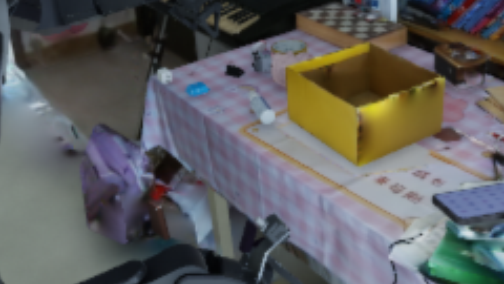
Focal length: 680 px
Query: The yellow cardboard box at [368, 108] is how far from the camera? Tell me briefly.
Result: Approximately 1157mm.
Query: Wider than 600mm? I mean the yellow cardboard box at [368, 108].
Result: No.
